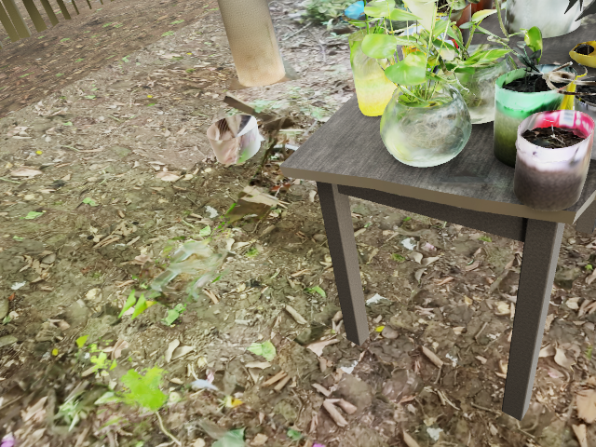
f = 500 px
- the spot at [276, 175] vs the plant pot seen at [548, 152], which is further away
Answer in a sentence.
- Of the spot at [276, 175] and the plant pot seen at [548, 152], the camera is farther from the spot at [276, 175].
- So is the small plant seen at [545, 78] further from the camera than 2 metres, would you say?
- No.
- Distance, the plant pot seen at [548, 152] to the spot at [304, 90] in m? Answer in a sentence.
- The actual distance between the plant pot seen at [548, 152] and the spot at [304, 90] is close to 1.71 metres.
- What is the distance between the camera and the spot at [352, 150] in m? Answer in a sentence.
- Along the camera's viewing axis, the spot at [352, 150] is 1.04 metres out.
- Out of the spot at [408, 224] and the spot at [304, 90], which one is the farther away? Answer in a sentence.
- Of the spot at [408, 224] and the spot at [304, 90], the more remote from the camera is the spot at [304, 90].
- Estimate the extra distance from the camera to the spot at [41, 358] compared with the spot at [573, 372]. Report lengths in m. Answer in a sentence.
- The camera's distance to the spot at [41, 358] is greater than its distance to the spot at [573, 372] by 0.35 metres.
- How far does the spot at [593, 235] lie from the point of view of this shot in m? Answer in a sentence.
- The z-distance from the camera to the spot at [593, 235] is 1.63 metres.
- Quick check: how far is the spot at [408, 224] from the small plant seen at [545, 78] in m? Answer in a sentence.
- The spot at [408, 224] and the small plant seen at [545, 78] are 1.08 metres apart.
